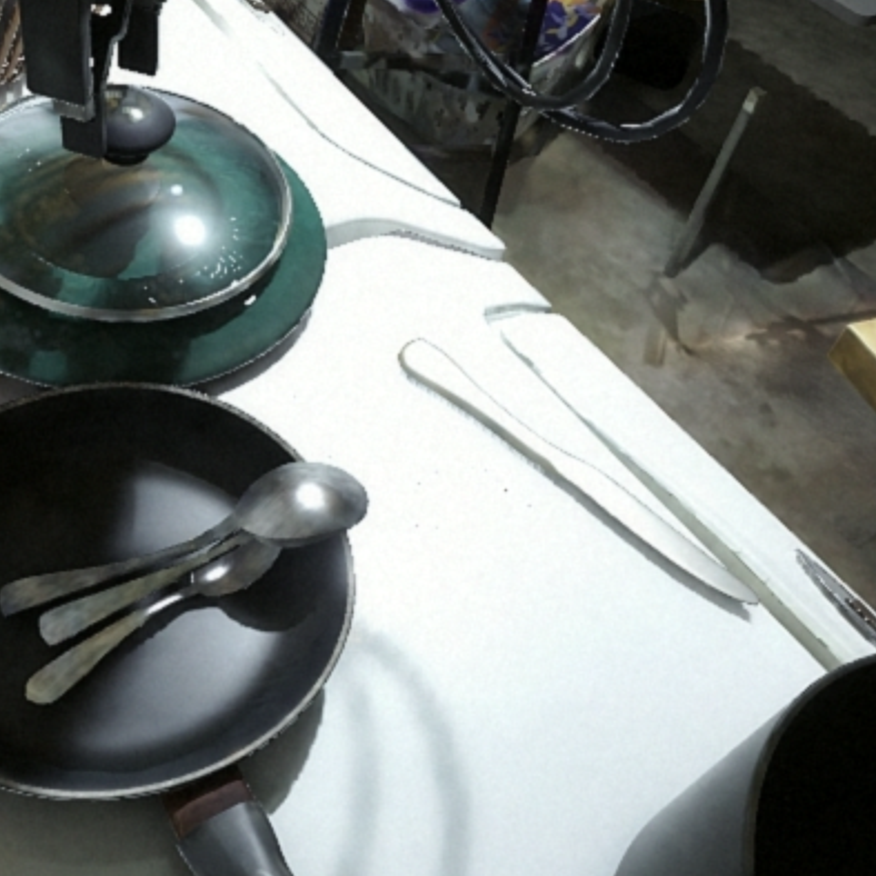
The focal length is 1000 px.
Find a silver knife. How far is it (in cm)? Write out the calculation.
Position in the image: (450, 385)
Endpoints: (402, 346), (760, 600)
Apparent size = √((760 - 402)² + (600 - 346)²) = 439 px
Real size ≈ 22.5 cm
Depth = focal length · real size / apparent size = 1000 · 22.5 / 439 = 51.3 cm
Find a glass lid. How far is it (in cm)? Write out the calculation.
Position in the image: (34, 205)
Endpoints: (116, 82), (116, 322)
Apparent size = 322 - 82 = 240 px
Real size ≈ 12.6 cm
Depth = focal length · real size / apparent size = 1000 · 12.6 / 240 = 52.5 cm
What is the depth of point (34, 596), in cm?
43.1
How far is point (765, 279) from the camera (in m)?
2.157
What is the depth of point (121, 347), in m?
0.512
